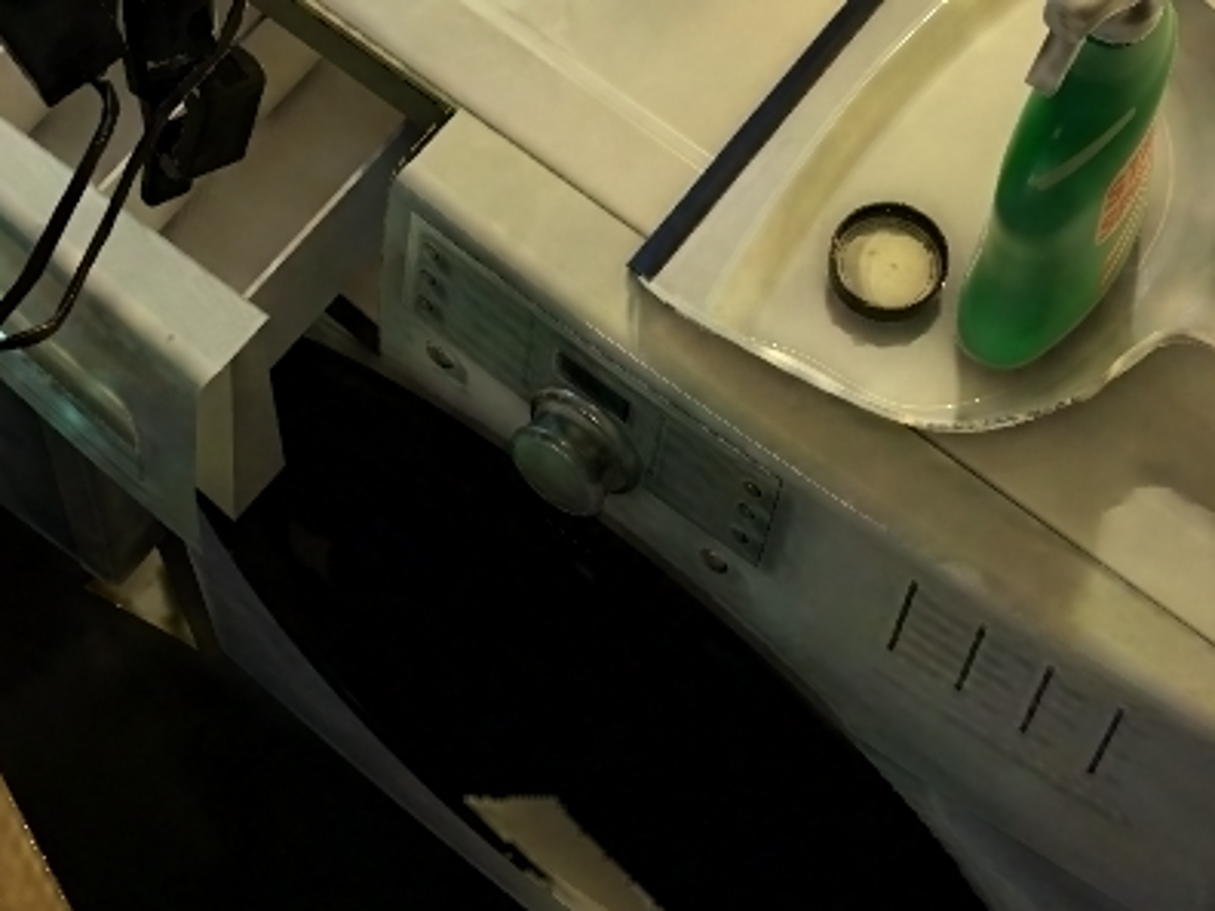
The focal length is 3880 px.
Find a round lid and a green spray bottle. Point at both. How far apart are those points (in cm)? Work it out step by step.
Round lid: pixel (900, 249), depth ≈ 162.5 cm
Green spray bottle: pixel (1060, 237), depth ≈ 151.6 cm
Gap across the image ≈ 5.1 cm
Depth gap = 162.5 − 151.6 = 10.9 cm
Total distance = √(gap across the image² + depth gap²) = √(5.1² + 10.9²) = 12.0 cm
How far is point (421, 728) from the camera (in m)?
2.08
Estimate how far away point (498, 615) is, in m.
1.83
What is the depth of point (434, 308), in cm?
170.2
